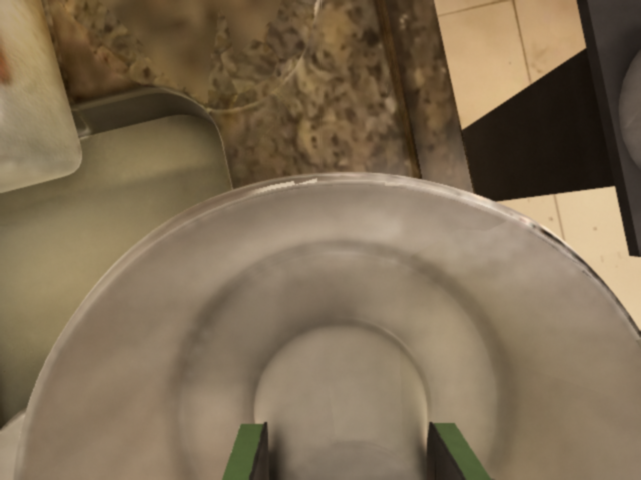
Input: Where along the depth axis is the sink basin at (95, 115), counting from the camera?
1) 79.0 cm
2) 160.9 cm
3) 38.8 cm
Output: 3
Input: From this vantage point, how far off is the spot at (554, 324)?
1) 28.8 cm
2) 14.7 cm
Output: 2
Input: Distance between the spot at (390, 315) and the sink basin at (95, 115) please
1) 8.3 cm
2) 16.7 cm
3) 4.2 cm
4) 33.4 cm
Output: 4
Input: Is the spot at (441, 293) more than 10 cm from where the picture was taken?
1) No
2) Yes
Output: 2
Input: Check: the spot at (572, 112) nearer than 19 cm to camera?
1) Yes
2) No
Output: 2
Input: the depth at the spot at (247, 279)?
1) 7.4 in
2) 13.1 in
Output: 1
